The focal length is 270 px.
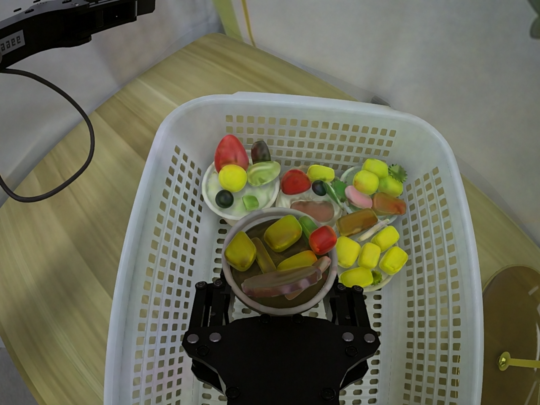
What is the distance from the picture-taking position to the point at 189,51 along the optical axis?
0.412 m

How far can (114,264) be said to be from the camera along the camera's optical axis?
0.256 meters

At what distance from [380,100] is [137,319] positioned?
1.270ft

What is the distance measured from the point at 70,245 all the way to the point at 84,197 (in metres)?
0.064

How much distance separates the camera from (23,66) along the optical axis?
0.207 metres

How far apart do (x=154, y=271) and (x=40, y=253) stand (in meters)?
0.222

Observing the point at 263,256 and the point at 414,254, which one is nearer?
the point at 263,256

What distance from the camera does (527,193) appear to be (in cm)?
25.9

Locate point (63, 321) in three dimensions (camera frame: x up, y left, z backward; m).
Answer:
(-0.133, 0.231, -0.223)

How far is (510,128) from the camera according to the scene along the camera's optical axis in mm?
221

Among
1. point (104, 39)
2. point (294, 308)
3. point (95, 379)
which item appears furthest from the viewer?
point (104, 39)

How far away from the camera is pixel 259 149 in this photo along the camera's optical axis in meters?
0.219

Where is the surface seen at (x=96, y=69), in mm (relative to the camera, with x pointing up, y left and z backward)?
(198, 258, -315)

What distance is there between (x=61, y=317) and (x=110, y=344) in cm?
17.1

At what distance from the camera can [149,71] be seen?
0.388m

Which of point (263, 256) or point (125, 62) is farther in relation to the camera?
point (125, 62)

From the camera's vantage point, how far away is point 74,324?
22.3 cm

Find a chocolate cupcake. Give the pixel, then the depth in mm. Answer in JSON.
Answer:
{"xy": [304, 256], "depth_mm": 146}

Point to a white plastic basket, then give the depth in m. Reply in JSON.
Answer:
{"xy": [417, 155], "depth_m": 0.237}
